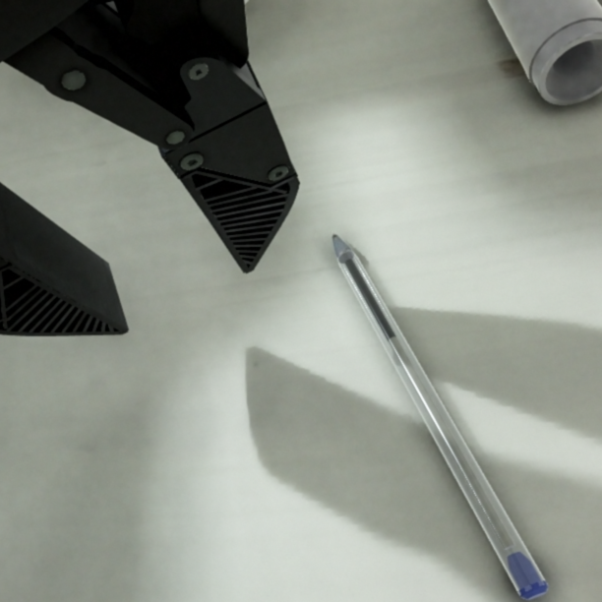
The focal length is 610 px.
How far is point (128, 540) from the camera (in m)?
0.196
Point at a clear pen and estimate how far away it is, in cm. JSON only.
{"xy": [490, 510], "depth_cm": 17.1}
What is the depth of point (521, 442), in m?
0.188
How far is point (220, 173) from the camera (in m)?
0.140
